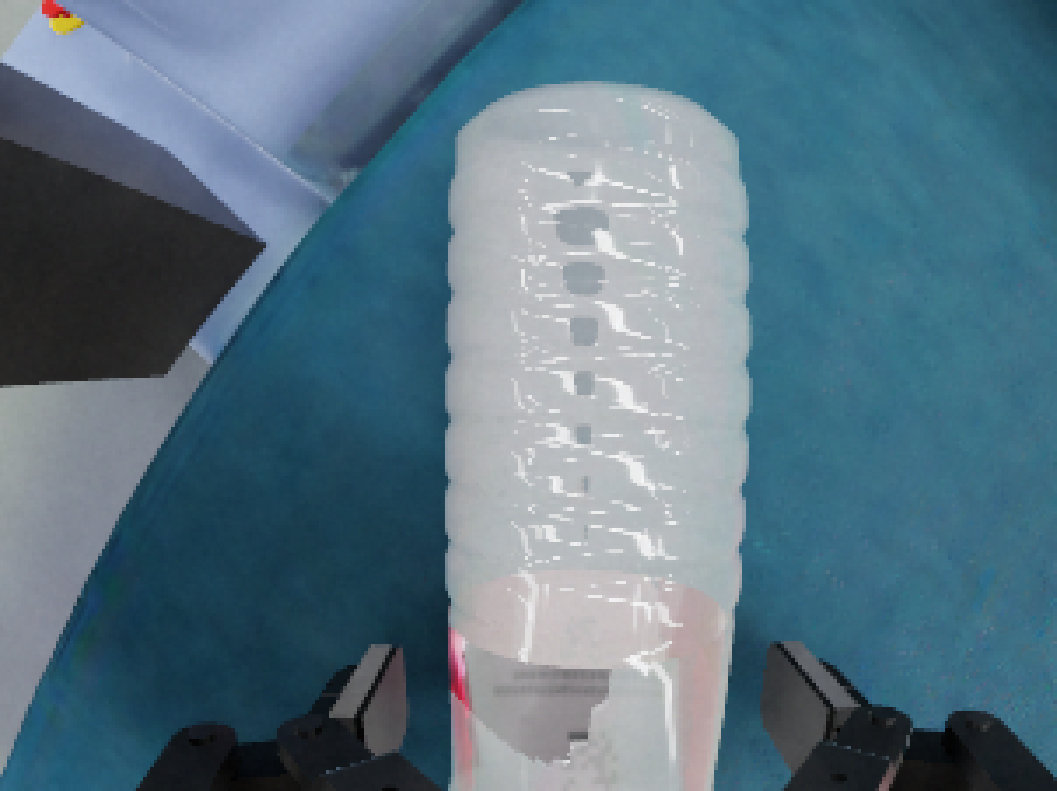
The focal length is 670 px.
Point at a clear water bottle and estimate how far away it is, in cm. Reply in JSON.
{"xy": [561, 575], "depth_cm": 11.6}
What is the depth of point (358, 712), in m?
0.115
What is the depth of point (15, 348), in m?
0.287
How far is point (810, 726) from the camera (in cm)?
12.1
